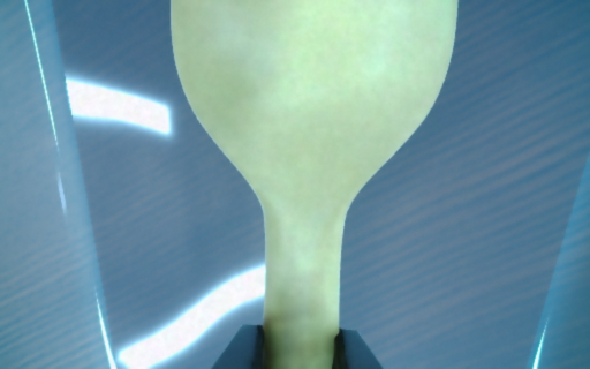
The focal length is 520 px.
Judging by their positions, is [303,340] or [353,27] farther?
[303,340]

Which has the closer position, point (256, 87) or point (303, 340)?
point (256, 87)

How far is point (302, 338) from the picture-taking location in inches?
3.40

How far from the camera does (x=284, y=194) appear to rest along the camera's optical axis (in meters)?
0.072

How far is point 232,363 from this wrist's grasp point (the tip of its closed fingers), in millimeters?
23

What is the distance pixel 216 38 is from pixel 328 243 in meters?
0.036

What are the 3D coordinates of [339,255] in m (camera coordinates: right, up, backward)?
(0.007, -0.011, -0.082)

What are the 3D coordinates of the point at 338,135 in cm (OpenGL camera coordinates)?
(0.5, 0.6, -6.3)

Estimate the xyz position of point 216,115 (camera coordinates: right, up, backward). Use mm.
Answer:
(-10, 8, -64)

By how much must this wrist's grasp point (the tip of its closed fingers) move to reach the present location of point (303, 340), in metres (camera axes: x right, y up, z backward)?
(0.001, 0.006, 0.010)

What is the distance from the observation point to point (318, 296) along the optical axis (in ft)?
0.271

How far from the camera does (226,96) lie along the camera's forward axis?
0.199 feet

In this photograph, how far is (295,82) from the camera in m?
0.057

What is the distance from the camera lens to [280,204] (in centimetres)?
7.4

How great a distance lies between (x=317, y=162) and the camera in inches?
2.65

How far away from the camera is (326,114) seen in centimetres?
6.0

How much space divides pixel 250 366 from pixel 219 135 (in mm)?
35

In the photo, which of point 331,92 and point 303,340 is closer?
point 331,92

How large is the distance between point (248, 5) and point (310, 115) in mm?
14

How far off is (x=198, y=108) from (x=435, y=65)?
0.029m

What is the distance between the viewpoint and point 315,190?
7.2 cm
